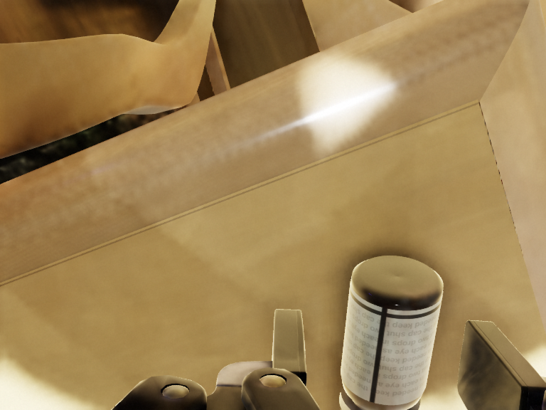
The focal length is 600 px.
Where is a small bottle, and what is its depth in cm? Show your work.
Position in the image: (379, 318)
Edge pixels: (345, 328), (434, 338)
Span in pixels = √((434 − 345)² + (338 − 328)²) = 90 px
True span ≈ 2.5 cm
Depth = focal length × true span / span in pixels = 600 × 2.5 / 90 = 16.7 cm
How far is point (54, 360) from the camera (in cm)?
19.9
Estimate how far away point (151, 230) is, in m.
0.179
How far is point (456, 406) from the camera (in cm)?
20.4
